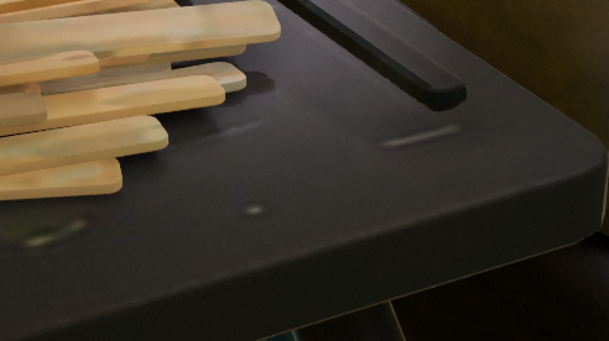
depth to point (209, 50): 457 mm.
closer: point (159, 73) or point (586, 279): Point (159, 73).
point (409, 303) range from camera: 669 mm.
depth at point (437, 325): 658 mm.
